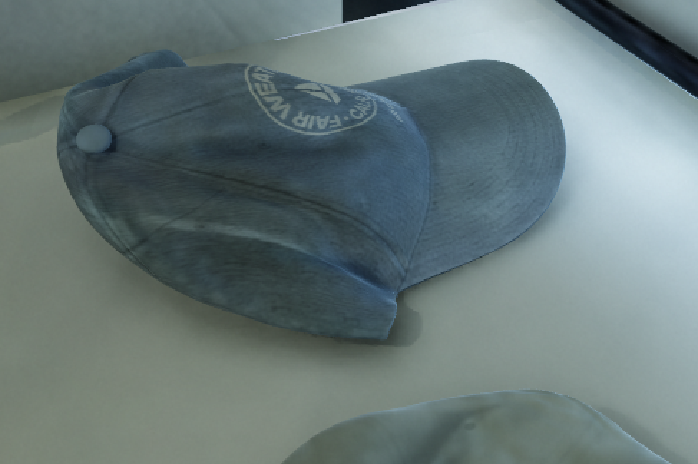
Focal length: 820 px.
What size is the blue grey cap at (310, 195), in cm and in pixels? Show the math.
True size: about 22.6 cm
Edges: (67, 187), (551, 203)
Apparent size = sqrt((551 - 67)^2 + (203 - 187)^2) = 484 px
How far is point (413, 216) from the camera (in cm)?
37.4
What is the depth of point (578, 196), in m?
0.43
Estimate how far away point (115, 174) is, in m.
0.34
